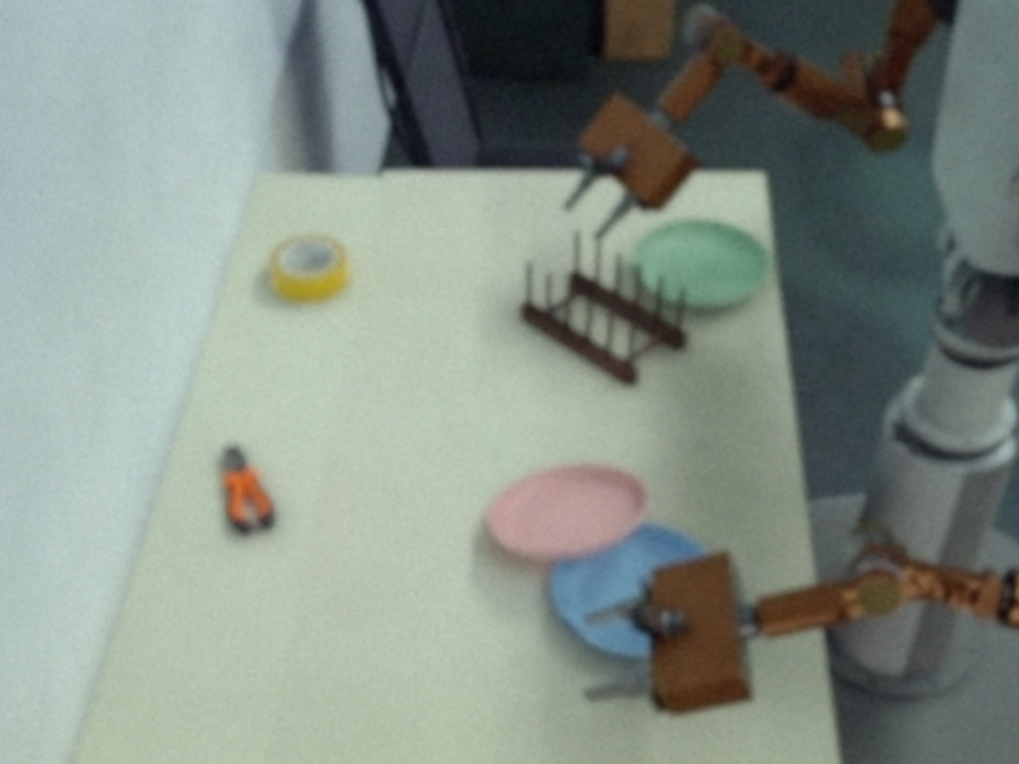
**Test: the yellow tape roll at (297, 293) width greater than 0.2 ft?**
Yes.

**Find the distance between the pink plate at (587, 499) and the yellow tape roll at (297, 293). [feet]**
2 ft.

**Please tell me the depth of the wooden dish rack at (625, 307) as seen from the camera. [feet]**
6 ft.

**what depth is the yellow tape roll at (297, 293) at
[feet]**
7 ft.

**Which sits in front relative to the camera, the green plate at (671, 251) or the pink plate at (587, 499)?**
The pink plate.

